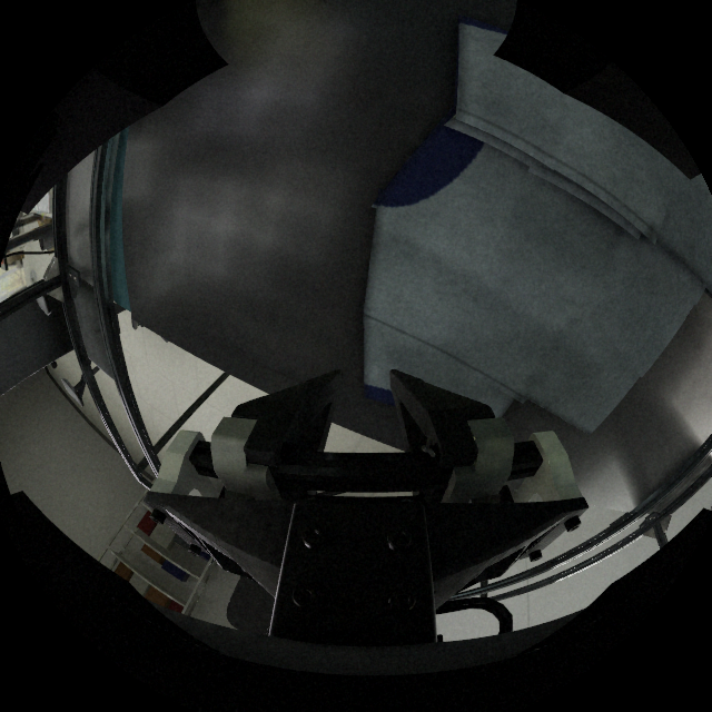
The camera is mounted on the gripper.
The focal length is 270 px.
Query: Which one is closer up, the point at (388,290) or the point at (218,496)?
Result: point at (218,496)
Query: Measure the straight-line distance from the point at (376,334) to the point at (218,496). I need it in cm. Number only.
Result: 13.3
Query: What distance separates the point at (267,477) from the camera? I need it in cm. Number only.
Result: 7.7
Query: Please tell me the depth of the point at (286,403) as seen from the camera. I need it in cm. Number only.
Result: 9.8
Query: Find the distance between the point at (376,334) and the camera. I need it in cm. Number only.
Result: 17.6
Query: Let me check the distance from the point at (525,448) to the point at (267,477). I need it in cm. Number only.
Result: 9.0
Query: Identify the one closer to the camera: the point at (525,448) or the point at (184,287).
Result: point at (525,448)
